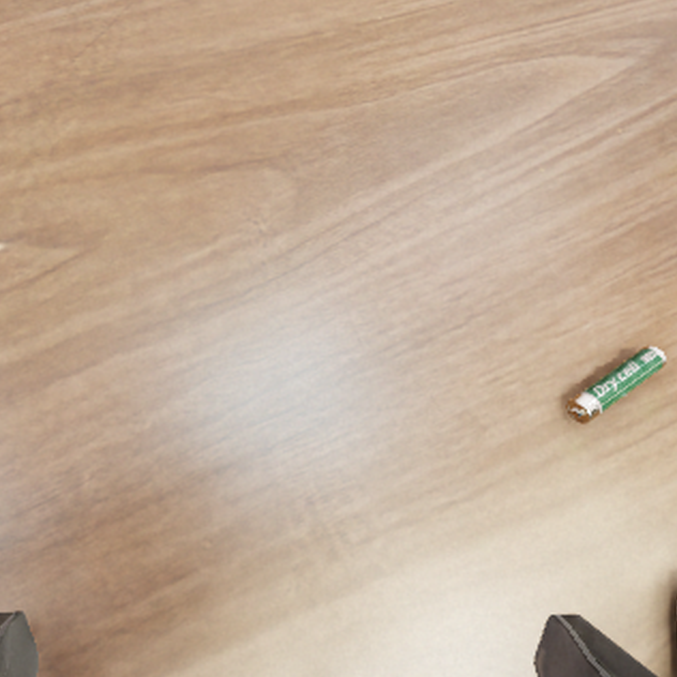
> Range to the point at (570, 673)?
Approximately 8.8 cm
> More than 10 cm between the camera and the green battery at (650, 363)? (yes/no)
Yes
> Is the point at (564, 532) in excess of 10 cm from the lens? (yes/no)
Yes
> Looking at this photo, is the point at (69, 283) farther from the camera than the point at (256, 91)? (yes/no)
No
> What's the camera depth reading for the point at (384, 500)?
Approximately 20.2 cm
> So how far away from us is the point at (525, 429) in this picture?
Approximately 22.5 cm
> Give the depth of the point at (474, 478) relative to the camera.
Approximately 21.3 cm
